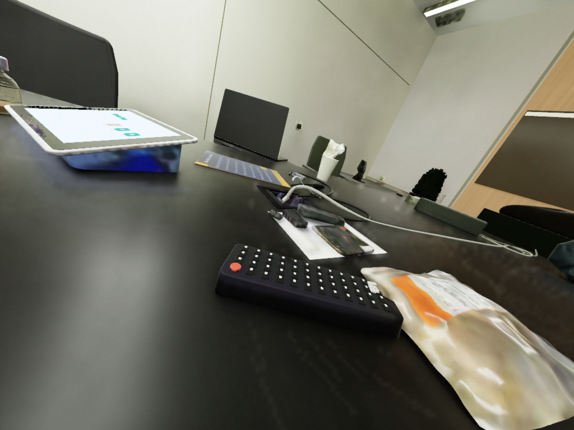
Along the viewing direction, how far away is the white paper sheet at (308, 244)? Use m. About 0.269 m.
Depth estimate for the black remote control at (273, 276), please. Use m. About 0.161 m.
From this vantage point, how far off is the long grey box at (447, 216)? Use m. About 1.001 m.
I need to know: is the tablet at (146, 138) over 0.2 m from the camera? Yep.
What distance is the dark screen at (241, 112) from the camera at? Use m. About 1.004 m.
From this vantage point, how far off is the plastic bag at (520, 378)? Use m. About 0.132 m.
From the camera's point of view, is the spot at pixel (451, 221) more than 0.7 m away? Yep.
Distance between the long grey box at (447, 216) and the dark screen at (241, 112) please
Use m. About 1.244 m.
